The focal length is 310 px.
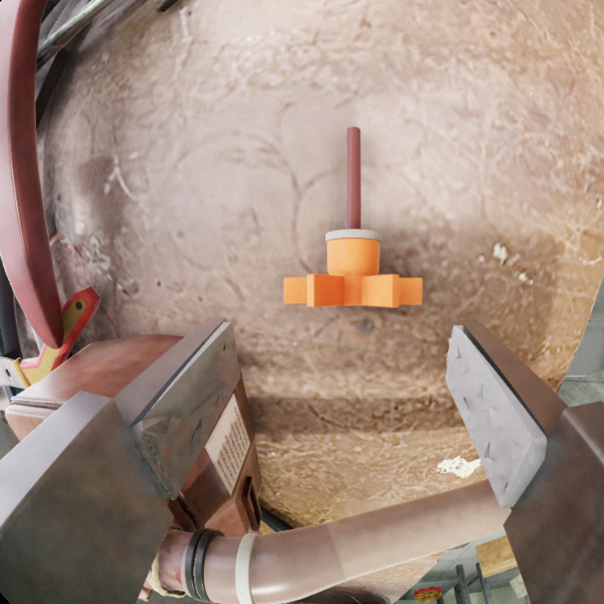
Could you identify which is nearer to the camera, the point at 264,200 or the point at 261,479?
the point at 264,200

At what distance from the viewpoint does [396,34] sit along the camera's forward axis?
0.207 feet

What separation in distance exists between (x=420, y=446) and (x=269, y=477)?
67 millimetres

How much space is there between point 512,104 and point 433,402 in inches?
4.02

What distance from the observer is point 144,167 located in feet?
0.29

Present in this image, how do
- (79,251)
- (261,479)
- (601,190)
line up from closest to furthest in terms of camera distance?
(601,190), (79,251), (261,479)

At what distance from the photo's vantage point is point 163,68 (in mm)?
76

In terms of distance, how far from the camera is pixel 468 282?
8.4 cm

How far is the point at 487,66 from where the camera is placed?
2.41 inches

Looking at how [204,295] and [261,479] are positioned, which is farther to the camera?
[261,479]

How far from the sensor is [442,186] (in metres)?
0.08

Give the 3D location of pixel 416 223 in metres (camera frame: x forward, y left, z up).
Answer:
(0.081, -0.032, 0.022)

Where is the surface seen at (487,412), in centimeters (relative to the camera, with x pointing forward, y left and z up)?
(4.3, -3.0, -1.9)

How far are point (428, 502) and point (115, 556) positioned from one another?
65 millimetres

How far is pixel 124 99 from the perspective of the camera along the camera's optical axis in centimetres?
8.1

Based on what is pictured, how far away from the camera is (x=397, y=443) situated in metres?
0.11

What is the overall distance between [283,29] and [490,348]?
10.0 cm
